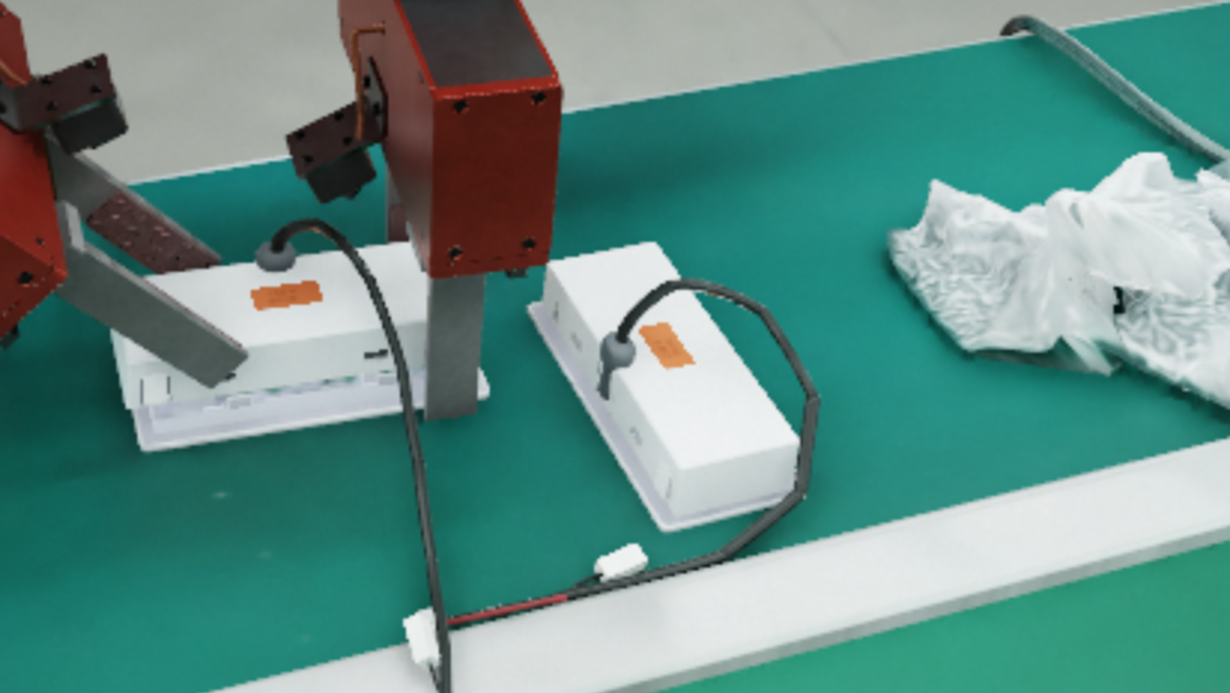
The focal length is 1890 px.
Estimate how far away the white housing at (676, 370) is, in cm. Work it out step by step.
Actual span ~ 5.4 cm
Endpoints: (609, 413), (725, 340)
Span in the image = sqrt((725 - 609)**2 + (413 - 340)**2) = 137 px
Distance = focal length * actual span / span in the image = 1890 * 5.4 / 137 = 74.5 cm
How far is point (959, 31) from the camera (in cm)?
252.6
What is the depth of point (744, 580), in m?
0.681
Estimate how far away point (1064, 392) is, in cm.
77.6
